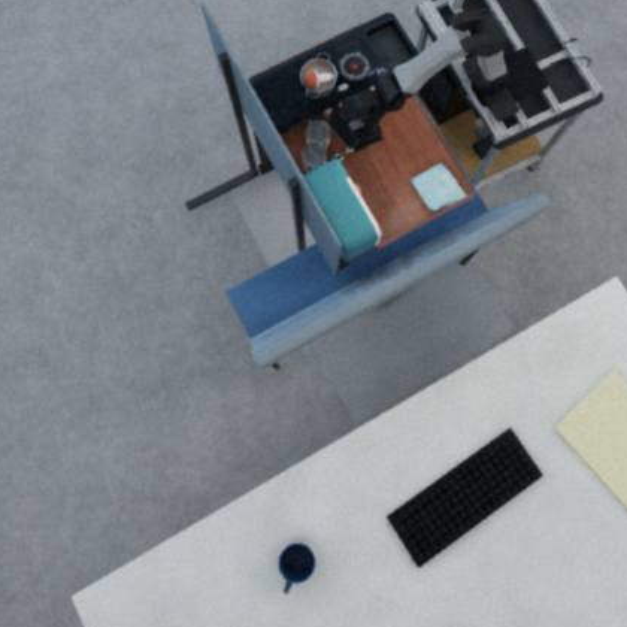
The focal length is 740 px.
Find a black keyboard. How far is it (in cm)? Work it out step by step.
Location: (505, 454)
Endpoints: (402, 541), (527, 452)
Size in pixels = sqrt((527 - 402)^2 + (541 - 452)^2) = 153 px
True size ≈ 35.6 cm
Depth = focal length * true size / size in pixels = 740 * 35.6 / 153 = 172.2 cm
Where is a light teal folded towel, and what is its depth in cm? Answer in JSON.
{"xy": [441, 181], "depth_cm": 196.3}
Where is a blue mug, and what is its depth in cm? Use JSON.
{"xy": [296, 560], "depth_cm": 167.1}
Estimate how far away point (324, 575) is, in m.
1.670
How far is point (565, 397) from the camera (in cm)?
179.9
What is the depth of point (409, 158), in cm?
198.8
